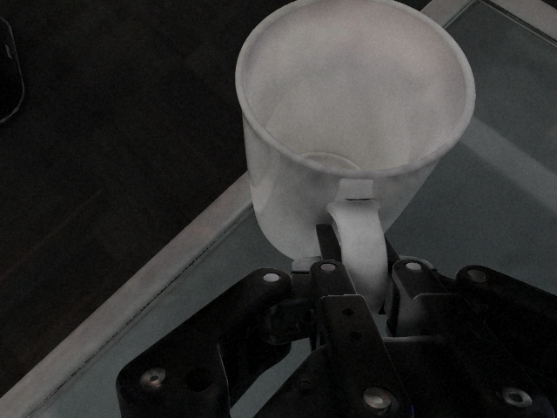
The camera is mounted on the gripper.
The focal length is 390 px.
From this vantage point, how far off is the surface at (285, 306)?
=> Around 0.118 m.
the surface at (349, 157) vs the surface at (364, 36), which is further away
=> The surface at (349, 157), by depth.
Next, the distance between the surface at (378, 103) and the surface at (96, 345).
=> My estimate is 0.268 m.
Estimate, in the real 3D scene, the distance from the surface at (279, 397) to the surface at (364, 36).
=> That's roughly 0.157 m.
